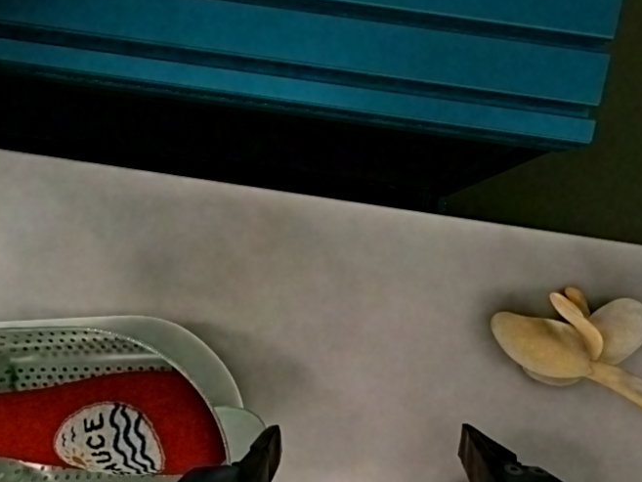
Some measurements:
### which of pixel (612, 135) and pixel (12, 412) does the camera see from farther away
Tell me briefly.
The farther one is pixel (612, 135).

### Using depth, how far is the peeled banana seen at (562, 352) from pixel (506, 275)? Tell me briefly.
Around 2.8 inches.

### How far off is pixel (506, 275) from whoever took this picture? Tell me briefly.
Estimated at 11.8 inches.

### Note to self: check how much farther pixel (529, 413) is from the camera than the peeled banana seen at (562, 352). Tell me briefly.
1.6 inches farther.

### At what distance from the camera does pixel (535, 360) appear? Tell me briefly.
Around 10.3 inches.

